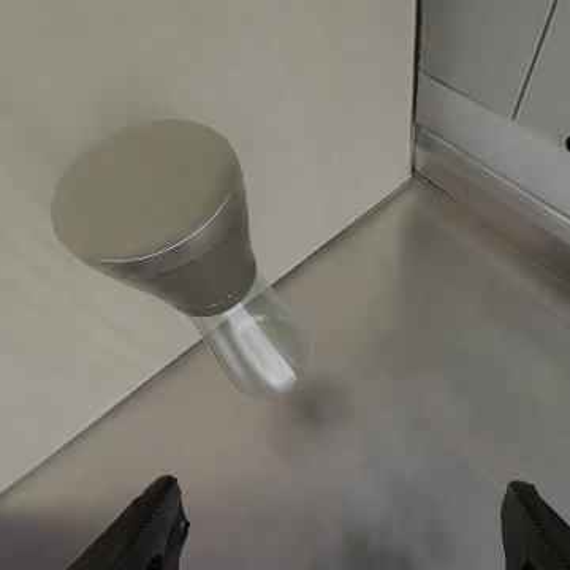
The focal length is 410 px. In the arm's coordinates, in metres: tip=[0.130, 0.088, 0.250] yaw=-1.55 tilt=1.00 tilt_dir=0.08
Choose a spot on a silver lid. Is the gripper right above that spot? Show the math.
Silver lid: at (171, 205)
Spot straight below the gripper: (366, 504)
Offset right in the picture ≈ -0.054 m
Offset up in the picture ≈ 0.081 m
Picture right, in the arm's axes = (cos(yaw), sin(yaw)) = (cos(-1.55), sin(-1.55)) = (0.021, -1.000)
Picture up, in the arm's axes = (-sin(yaw), cos(yaw)) = (1.000, 0.021)
Move = offset right × picture right + offset up × picture up = -0.054 × (0.021, -1.000) + 0.081 × (1.000, 0.021) = (0.080, 0.056) m
Goal = tip + move = (0.130, 0.088) + (0.080, 0.056) = (0.210, 0.144) m
Length of the move = √(0.080² + 0.056²) = 0.098 m
Lined up (within 0.02 m)? 0.098 ≥ 0.02, so no
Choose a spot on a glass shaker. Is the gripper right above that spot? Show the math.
Glass shaker: at (273, 334)
Spot straight below the gripper: (366, 504)
Offset right in the picture ≈ -0.047 m
Offset up in the picture ≈ 0.081 m
Picture right, in the arm's axes = (cos(yaw), sin(yaw)) = (cos(-1.55), sin(-1.55)) = (0.021, -1.000)
Picture up, in the arm's axes = (-sin(yaw), cos(yaw)) = (1.000, 0.021)
Move = offset right × picture right + offset up × picture up = -0.047 × (0.021, -1.000) + 0.081 × (1.000, 0.021) = (0.080, 0.049) m
Goal = tip + move = (0.130, 0.088) + (0.080, 0.049) = (0.210, 0.137) m
Length of the move = √(0.080² + 0.049²) = 0.094 m
Lined up (within 0.02 m)? 0.094 ≥ 0.02, so no
